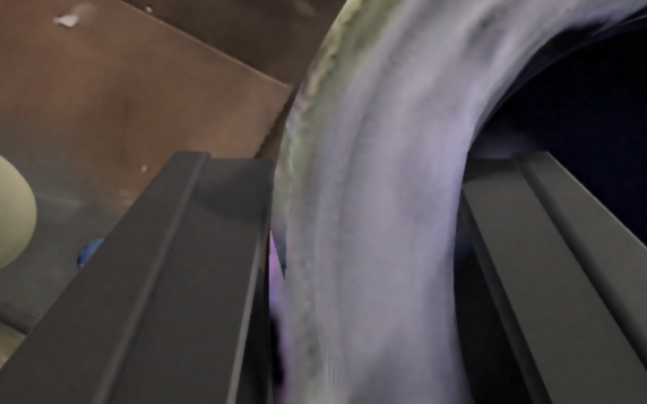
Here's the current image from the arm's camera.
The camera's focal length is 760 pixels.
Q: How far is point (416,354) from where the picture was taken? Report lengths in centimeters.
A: approximately 7.5 cm
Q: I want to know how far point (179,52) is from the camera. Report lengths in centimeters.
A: approximately 52.6 cm
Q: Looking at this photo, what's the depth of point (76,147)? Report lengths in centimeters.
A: approximately 51.0 cm
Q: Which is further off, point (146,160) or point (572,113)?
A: point (146,160)
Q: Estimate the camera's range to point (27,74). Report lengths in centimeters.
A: approximately 51.7 cm
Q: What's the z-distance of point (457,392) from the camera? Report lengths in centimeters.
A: approximately 7.5 cm
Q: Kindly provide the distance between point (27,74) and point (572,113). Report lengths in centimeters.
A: approximately 44.8 cm
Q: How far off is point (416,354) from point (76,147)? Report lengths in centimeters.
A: approximately 47.2 cm
